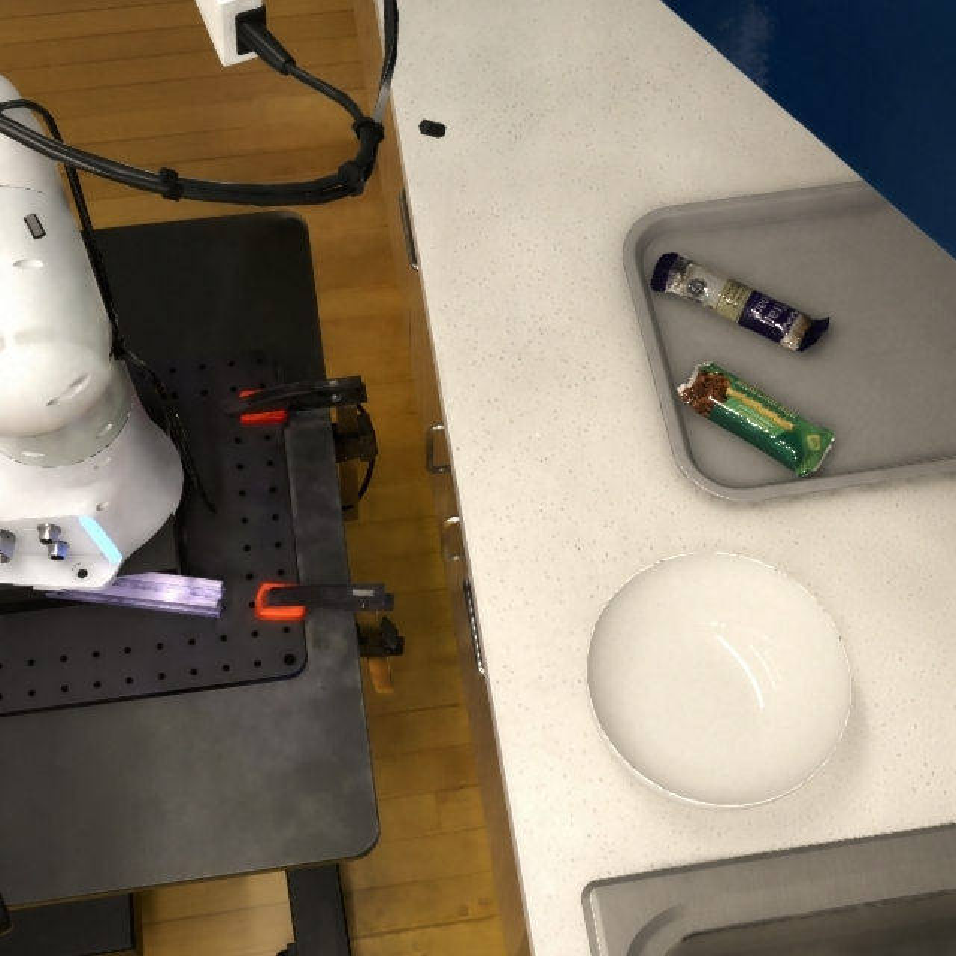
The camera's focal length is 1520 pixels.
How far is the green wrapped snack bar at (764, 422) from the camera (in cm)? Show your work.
Actual size ≈ 13.1 cm
Edges: (691, 377), (823, 458)
Size in pixels = √((823 − 691)² + (458 − 377)²) = 155 px
Depth = focal length × actual size / size in pixels = 1520 × 13.1 / 155 = 128.5 cm
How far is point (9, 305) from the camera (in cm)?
85.6
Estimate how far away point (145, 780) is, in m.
1.186
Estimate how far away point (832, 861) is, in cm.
115.4
